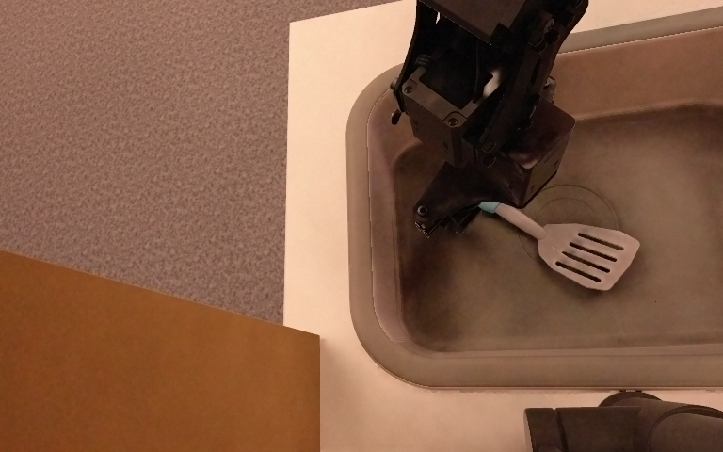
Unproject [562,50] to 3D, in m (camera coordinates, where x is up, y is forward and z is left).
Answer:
(0.094, 0.256, -0.108)

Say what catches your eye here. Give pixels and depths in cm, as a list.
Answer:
- grey spatula (554, 248): 28.5 cm

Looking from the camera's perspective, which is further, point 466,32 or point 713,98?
point 713,98

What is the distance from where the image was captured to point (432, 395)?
0.223m

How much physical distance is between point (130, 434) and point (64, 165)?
4.202ft

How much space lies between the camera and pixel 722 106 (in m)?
0.289

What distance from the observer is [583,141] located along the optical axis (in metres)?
0.305

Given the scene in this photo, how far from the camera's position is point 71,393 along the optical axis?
0.092m

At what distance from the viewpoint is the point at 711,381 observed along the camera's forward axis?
197mm

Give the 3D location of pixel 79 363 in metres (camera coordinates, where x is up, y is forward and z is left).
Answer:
(-0.027, 0.094, 0.056)

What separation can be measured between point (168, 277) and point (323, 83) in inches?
33.12

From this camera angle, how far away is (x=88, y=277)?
0.323ft

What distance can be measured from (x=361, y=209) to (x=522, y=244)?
0.360ft

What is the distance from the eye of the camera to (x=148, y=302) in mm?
116

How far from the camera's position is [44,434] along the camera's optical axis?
0.085 metres

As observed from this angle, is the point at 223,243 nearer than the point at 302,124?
No

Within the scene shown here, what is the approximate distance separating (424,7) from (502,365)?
15.4 centimetres

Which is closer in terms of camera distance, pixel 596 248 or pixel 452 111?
pixel 452 111
